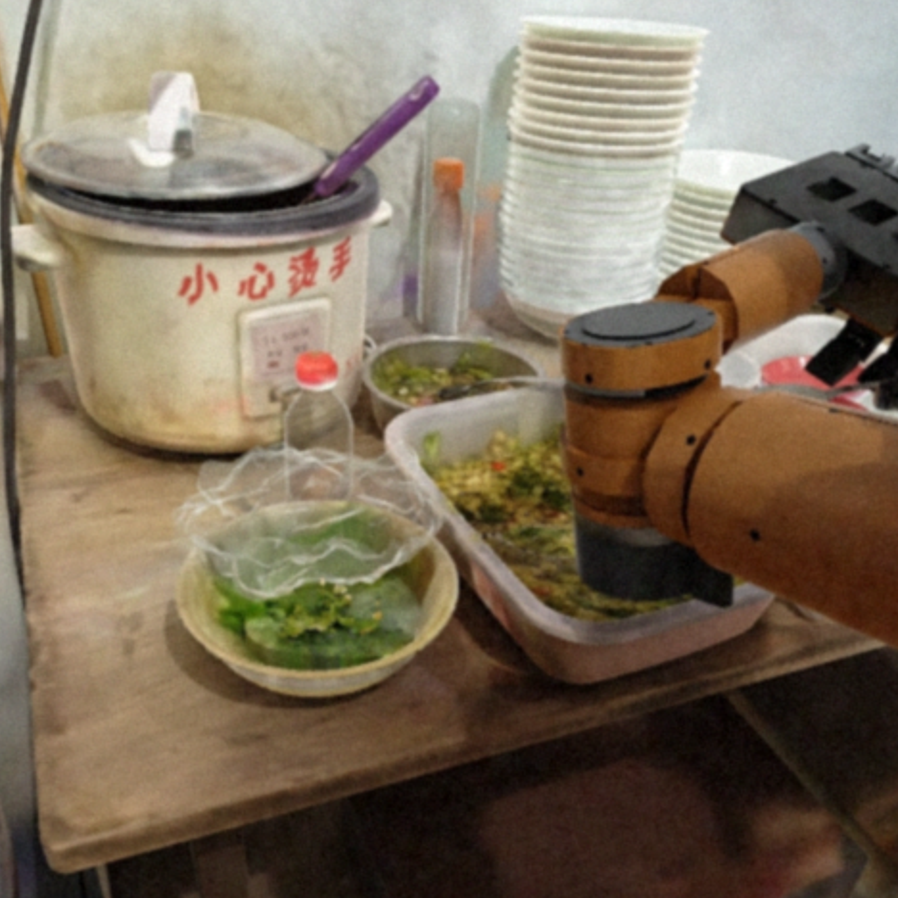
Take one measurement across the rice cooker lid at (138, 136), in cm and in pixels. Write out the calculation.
True span ≈ 21.9 cm
Edges: (35, 136), (299, 136)
Span in the image = 299 - 35 = 264 px
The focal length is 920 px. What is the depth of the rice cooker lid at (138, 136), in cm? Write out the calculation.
Distance = focal length * true span / span in the image = 920 * 21.9 / 264 = 76.3 cm
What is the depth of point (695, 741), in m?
1.373
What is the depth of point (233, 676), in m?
0.587
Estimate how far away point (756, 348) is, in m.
0.865
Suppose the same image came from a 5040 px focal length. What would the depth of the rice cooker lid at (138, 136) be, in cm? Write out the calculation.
Distance = focal length * true span / span in the image = 5040 * 21.9 / 264 = 418.1 cm
